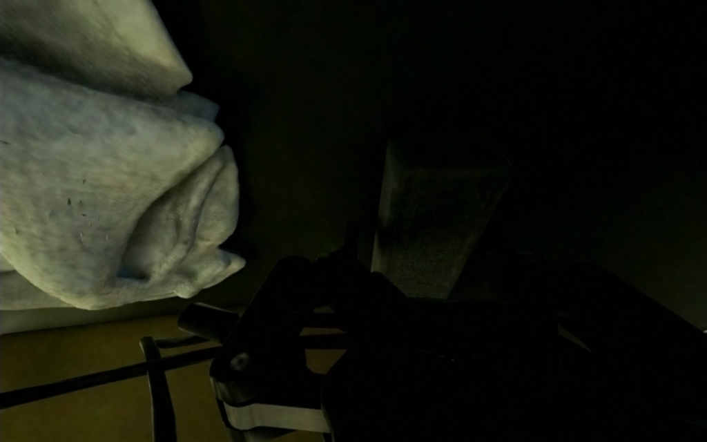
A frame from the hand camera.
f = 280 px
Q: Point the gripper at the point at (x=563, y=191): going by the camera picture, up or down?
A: Should be up.
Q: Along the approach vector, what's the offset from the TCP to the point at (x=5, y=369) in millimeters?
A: 10 mm forward.
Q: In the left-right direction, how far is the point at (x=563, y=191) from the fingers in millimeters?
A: Estimate: 86 mm to the right.
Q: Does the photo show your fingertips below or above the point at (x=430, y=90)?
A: The fingertips appear below the point at (x=430, y=90) in the photo.
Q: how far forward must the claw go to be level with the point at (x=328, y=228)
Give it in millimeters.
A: 8 mm from the fingertips.
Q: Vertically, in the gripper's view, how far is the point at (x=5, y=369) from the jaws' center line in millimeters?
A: 144 mm down.
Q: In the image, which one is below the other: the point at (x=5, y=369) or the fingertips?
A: In the image, the point at (x=5, y=369) is below the fingertips.
